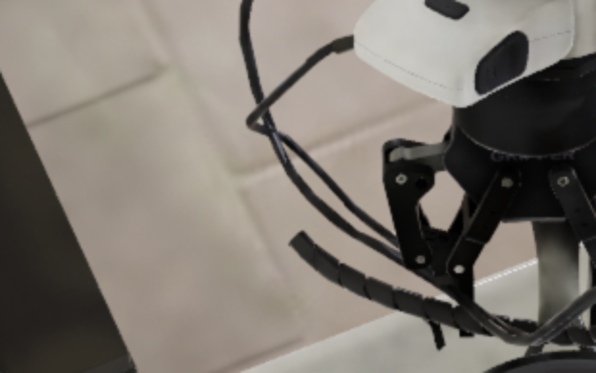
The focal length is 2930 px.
(1) What is the direct line distance between the spot at (443, 60) and the spot at (393, 272)?
A. 1 foot B. 2 feet C. 4 feet
Solution: C.
(2) Which is more close to camera, the spot at (393, 272) or the spot at (502, 75)?
A. the spot at (502, 75) B. the spot at (393, 272)
Solution: A.
(3) Is the spot at (275, 333) more than 6 feet from where the picture was taken?
A. No B. Yes
Solution: B.
(4) Need the closer of the spot at (443, 60) and the spot at (120, 91) to the camera.
A. the spot at (443, 60) B. the spot at (120, 91)
Solution: A.
(5) Measure how far the spot at (239, 154) and the spot at (502, 75) are from each other.
A. 5 feet B. 2 feet
Solution: A.
(6) Give me the direct distance from the spot at (275, 333) to the spot at (120, 91). Give it in feet.
Solution: 1 foot
(7) In this picture, how far from the camera is the spot at (179, 154)?
A. 15 feet B. 9 feet
Solution: B.
